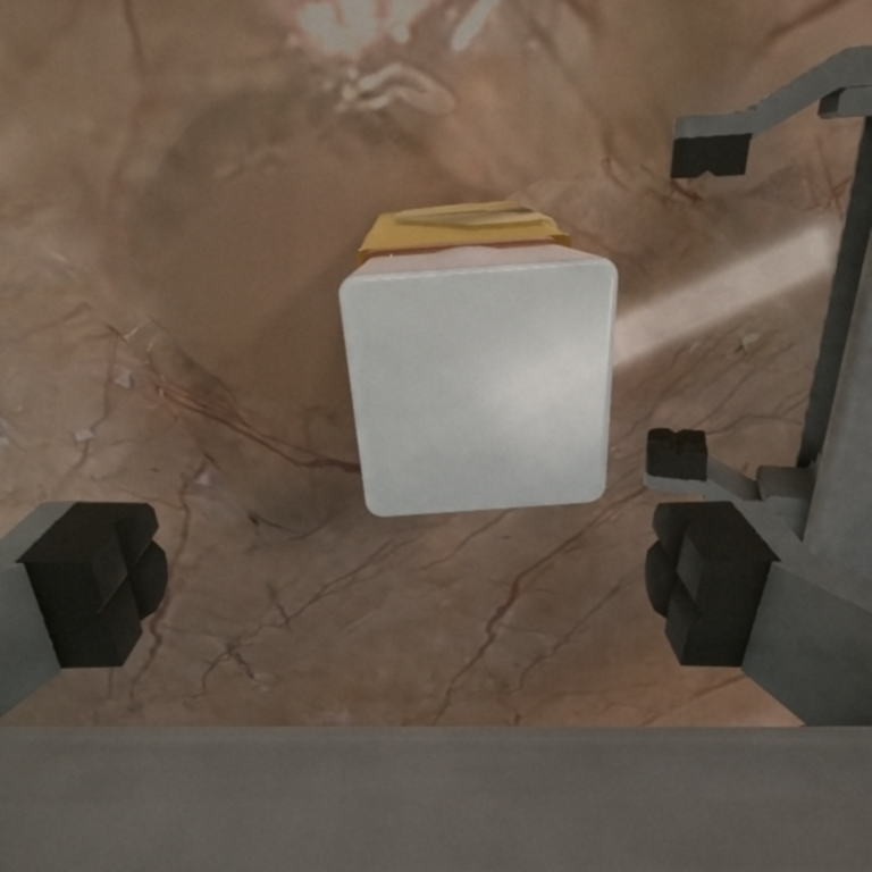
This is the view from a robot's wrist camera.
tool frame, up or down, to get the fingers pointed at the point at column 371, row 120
Up.
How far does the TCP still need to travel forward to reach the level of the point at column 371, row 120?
Roughly 0.182 m.
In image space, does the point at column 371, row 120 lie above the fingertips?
Yes.
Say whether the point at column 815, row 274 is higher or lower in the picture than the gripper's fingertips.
Higher.
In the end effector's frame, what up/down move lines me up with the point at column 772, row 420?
0.063 m down.
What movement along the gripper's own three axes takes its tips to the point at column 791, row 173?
0.148 m to the right, 0.046 m up and 0.187 m forward.
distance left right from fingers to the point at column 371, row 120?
0.020 m to the left.
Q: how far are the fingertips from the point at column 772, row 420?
Roughly 0.257 m.
